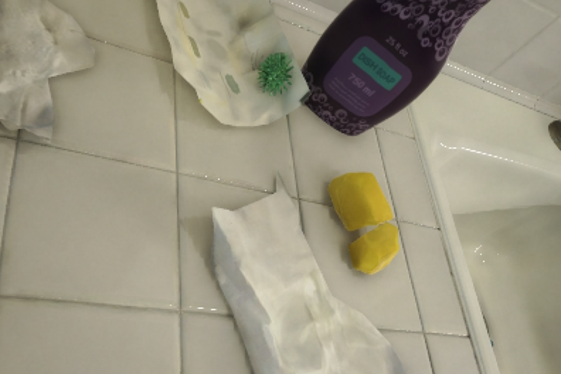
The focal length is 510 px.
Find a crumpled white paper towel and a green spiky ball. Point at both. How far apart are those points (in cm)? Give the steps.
Crumpled white paper towel: pixel (309, 373), depth ≈ 35.6 cm
Green spiky ball: pixel (276, 71), depth ≈ 45.5 cm
Offset in the image plane ≈ 24.2 cm
Depth offset = 45.5 - 35.6 = 9.9 cm
Straight-line distance = √(offset in the image plane² + depth offset²) = √(24.2² + 9.9²) = 26.1 cm
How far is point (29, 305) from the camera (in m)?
0.299
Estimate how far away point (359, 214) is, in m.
0.433
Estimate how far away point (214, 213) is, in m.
0.356
